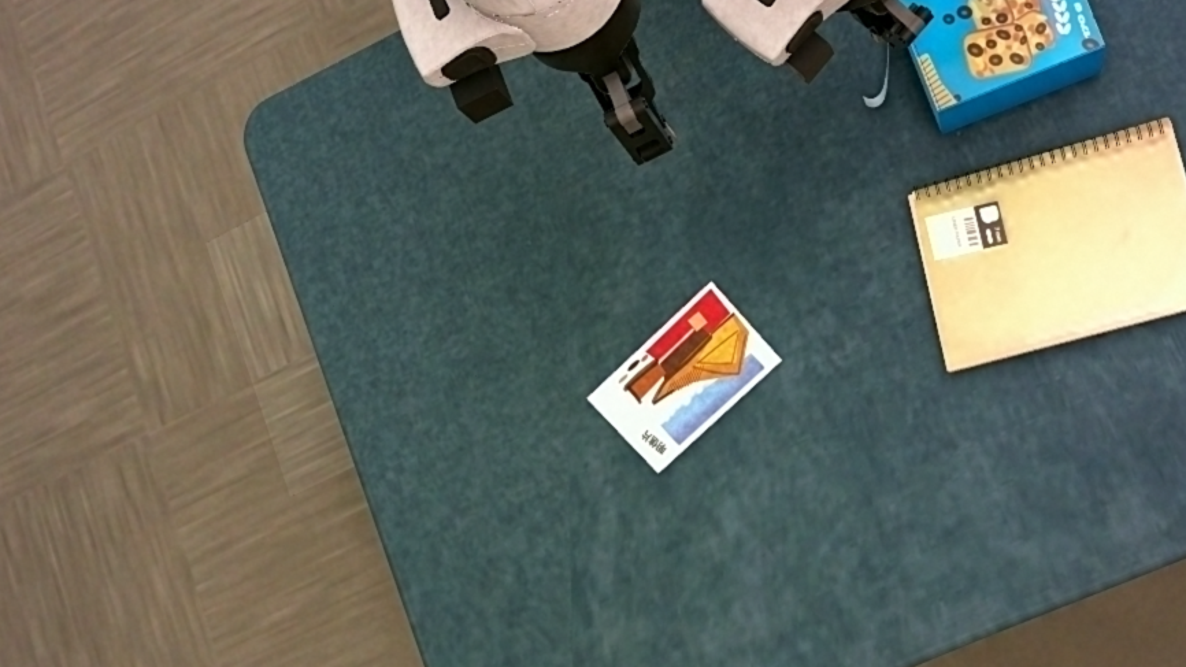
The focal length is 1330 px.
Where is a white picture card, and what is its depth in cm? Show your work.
Position in the image: (695, 360)
Opposite edges: (621, 435), (746, 321)
Size in pixels = sqrt((746 - 621)^2 + (435 - 321)^2) = 169 px
Real size: about 14.5 cm
Distance from the camera = focal length * real size / size in pixels = 1330 * 14.5 / 169 = 114.1 cm
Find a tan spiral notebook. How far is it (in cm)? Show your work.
Position in the image: (1029, 258)
Opposite edges: (1036, 155), (1084, 338)
Size in pixels = sqrt((1084 - 1036)^2 + (338 - 155)^2) = 189 px
Real size: about 15.6 cm
Distance from the camera = focal length * real size / size in pixels = 1330 * 15.6 / 189 = 109.8 cm
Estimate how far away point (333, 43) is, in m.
2.144
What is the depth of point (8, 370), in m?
2.227
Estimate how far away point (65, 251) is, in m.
2.228
